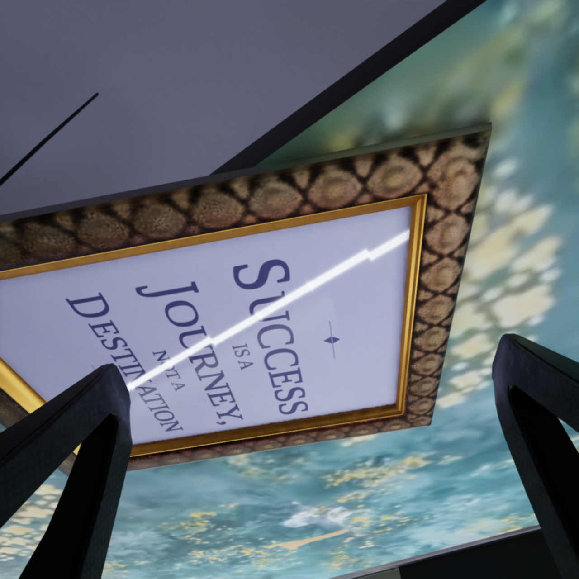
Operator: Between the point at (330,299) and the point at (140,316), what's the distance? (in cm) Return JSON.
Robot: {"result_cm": 8.4}
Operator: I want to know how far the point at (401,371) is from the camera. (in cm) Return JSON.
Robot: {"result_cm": 20.6}
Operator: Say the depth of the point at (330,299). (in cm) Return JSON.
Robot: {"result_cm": 17.1}
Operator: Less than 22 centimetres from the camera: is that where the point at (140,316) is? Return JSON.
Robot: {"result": true}
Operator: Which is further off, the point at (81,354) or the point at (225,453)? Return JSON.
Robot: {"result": "point at (225,453)"}
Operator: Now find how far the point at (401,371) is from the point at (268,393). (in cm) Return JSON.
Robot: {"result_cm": 7.4}
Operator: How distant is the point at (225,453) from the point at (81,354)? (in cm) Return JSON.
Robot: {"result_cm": 11.2}
